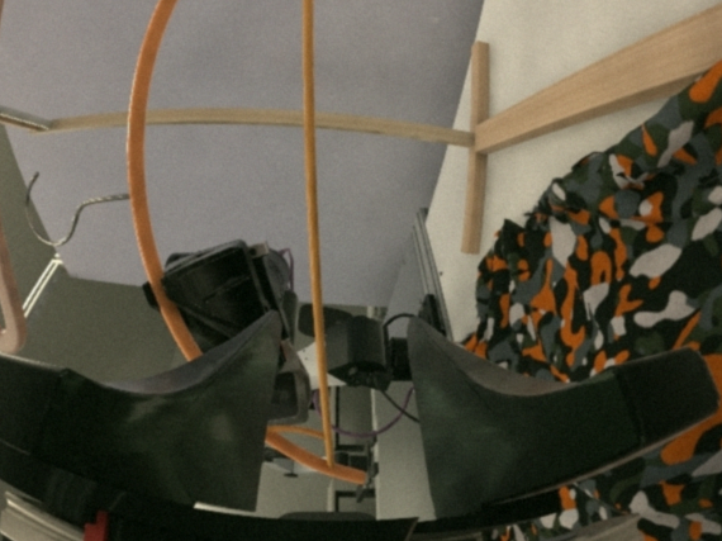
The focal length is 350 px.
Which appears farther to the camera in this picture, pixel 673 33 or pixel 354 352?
pixel 354 352

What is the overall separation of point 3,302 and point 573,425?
0.222 meters

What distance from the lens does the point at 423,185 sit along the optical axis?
0.626 metres

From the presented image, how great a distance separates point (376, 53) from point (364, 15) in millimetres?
63

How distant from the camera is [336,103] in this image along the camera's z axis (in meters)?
0.508

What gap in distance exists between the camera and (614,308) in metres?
0.167

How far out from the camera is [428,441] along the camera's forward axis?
10.9 centimetres

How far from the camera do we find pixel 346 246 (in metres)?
0.730

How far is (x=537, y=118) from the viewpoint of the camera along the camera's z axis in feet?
0.783

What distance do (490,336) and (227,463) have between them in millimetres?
282

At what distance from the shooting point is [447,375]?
9.0 centimetres

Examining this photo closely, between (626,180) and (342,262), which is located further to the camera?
(342,262)

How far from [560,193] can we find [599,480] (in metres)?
0.182

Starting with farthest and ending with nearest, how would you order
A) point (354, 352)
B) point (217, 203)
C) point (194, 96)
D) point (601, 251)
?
1. point (217, 203)
2. point (194, 96)
3. point (354, 352)
4. point (601, 251)

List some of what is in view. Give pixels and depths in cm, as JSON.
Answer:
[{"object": "beige hanger", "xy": [10, 305], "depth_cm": 11.2}, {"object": "orange hanger", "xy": [152, 271], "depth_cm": 16.3}, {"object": "wooden clothes rack", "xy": [655, 74], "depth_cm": 11.7}]

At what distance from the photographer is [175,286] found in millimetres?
170

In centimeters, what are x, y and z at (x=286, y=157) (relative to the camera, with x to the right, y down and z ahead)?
(-12.8, -19.4, 57.5)

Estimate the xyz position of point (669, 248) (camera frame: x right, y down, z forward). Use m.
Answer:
(0.160, -0.009, 0.132)
